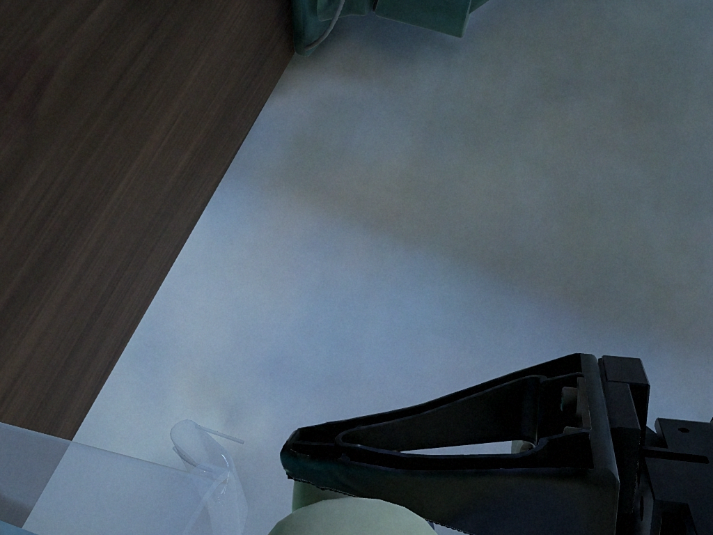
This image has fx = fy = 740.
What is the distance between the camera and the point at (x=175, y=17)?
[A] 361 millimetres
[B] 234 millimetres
[A]
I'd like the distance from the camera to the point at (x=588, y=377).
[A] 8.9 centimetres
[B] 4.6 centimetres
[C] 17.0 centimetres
[C]
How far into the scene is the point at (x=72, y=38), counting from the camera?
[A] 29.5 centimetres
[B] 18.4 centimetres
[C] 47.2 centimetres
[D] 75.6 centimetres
[A]
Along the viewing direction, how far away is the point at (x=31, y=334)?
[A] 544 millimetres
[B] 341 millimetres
[B]
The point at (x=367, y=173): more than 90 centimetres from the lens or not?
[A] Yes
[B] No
[B]
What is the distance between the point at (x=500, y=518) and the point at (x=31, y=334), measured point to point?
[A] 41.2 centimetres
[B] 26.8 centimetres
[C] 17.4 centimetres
[B]
